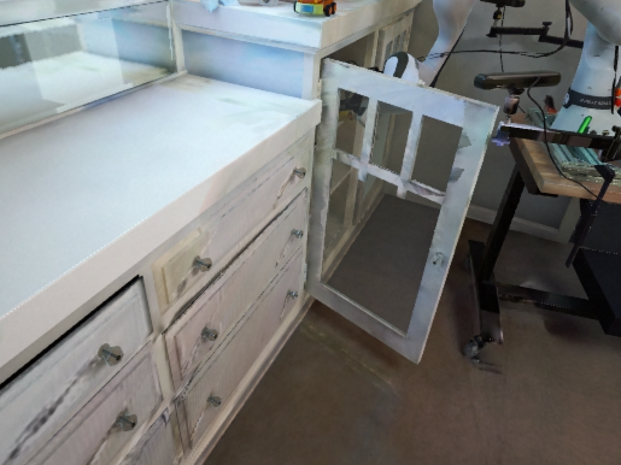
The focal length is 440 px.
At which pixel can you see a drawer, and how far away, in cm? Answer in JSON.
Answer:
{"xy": [175, 266], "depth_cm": 84.3}

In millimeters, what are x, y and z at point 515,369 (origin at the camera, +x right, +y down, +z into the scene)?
(722, 481, 1579)

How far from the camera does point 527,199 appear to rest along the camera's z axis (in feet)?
7.235

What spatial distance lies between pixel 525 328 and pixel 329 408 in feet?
2.834

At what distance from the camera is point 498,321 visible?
1.578 m

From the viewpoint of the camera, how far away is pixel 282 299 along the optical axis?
1.468m

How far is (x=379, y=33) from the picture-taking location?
62.45 inches

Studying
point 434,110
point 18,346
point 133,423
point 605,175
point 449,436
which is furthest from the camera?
point 449,436

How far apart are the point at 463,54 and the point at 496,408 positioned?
1480 millimetres

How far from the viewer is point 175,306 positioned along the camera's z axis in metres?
0.898

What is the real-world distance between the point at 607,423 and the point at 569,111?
99.7cm

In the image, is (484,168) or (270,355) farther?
(484,168)

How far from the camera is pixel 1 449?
58.9cm

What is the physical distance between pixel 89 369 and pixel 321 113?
88.0 cm

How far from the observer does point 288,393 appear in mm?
1440

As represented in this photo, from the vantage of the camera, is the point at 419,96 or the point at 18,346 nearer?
the point at 18,346

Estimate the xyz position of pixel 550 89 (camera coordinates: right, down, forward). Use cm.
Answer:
(104.9, -62.6, 190.7)

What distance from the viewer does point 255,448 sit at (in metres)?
1.291
